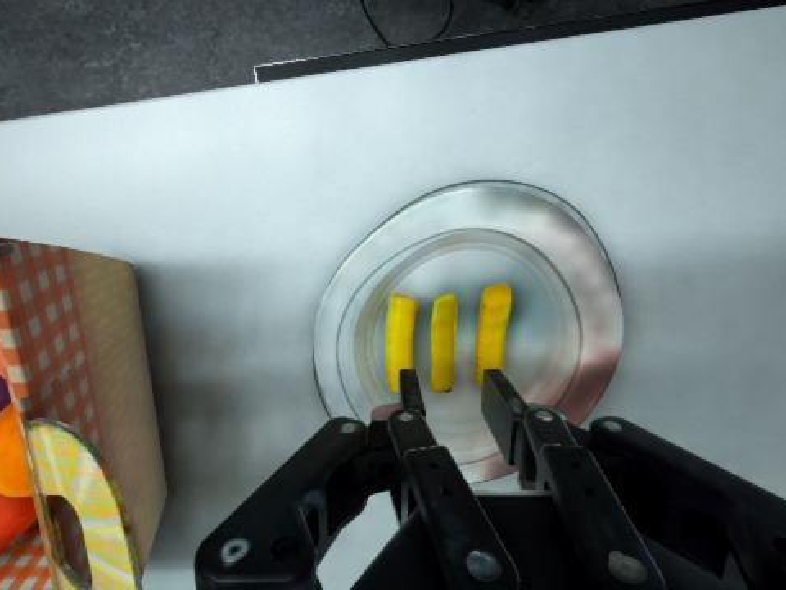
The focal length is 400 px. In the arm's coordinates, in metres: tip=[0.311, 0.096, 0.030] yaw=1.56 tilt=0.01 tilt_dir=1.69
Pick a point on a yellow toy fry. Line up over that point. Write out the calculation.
Yellow toy fry: pixel (439, 364)
Where the gripper would land: (433, 355)
Error right in the picture ≈ 0.003 m
Error up in the picture ≈ -0.005 m
Picture right, in the arm's axes = (cos(yaw), sin(yaw)) = (cos(1.56), sin(1.56)) = (0.011, 1.000)
Picture up, in the arm's axes = (-sin(yaw), cos(yaw)) = (-1.000, 0.011)
Move = error right × picture right + error up × picture up = 0.003 × (0.011, 1.000) + (-0.005) × (-1.000, 0.011) = (0.005, 0.003) m
New position = tip + move = (0.311, 0.096) + (0.005, 0.003) = (0.316, 0.099) m
Distance to move = √(0.005² + 0.003²) = 0.006 m
Lined up to begin with (within 0.02 m)? 0.006 < 0.02, so yes
